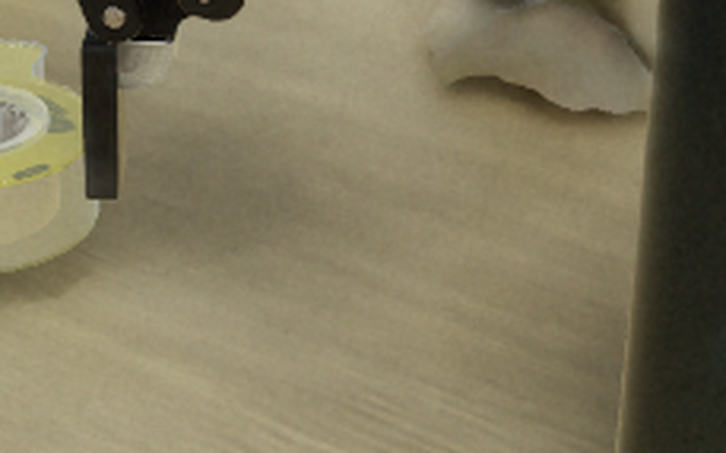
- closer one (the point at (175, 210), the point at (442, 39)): the point at (175, 210)
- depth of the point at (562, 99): 17.7 in
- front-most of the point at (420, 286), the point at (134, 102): the point at (420, 286)
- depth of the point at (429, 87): 18.4 in
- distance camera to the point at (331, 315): 14.2 in
